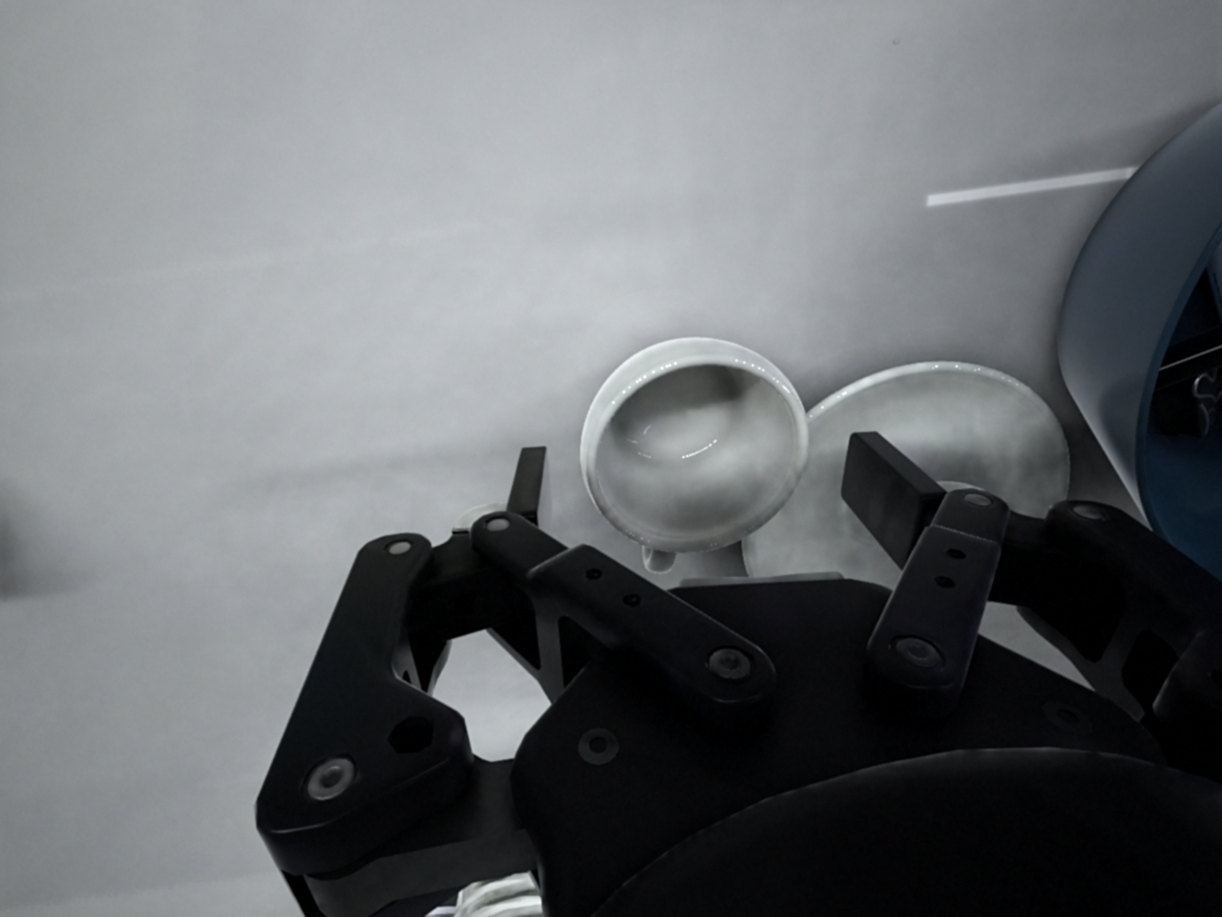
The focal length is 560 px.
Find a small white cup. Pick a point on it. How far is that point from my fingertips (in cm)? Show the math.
Where the fingertips would meet: pixel (691, 450), depth ≈ 17.3 cm
Small white cup: pixel (739, 453), depth ≈ 18.9 cm
Forward = object depth - fingertip depth = 18.9 - 17.3 = 1.6 cm
Right of the fingertips ≈ 1.9 cm
Down from the fingertips ≈ 0.1 cm
Total distance = √(forward² + right² + down²) = √(1.6² + 1.9² + 0.1²) = 2.5 cm
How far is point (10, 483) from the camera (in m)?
0.20
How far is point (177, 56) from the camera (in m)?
0.15
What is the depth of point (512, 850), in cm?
7.0
